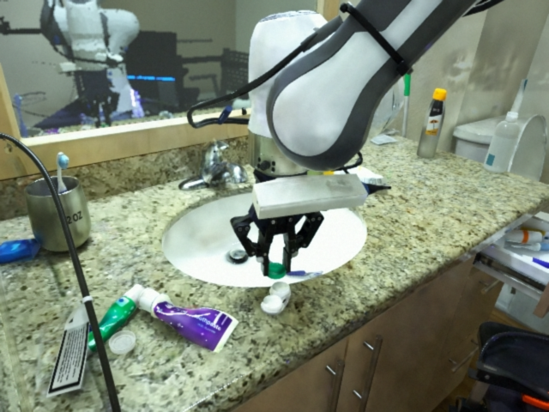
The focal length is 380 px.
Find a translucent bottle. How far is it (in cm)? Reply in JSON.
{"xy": [500, 139], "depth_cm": 101.1}
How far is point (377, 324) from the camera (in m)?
0.671
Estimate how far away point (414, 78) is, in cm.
136.3
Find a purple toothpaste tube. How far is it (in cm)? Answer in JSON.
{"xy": [190, 326], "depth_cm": 48.1}
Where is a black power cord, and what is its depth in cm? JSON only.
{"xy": [75, 366], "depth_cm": 41.2}
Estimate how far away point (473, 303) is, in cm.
101.0
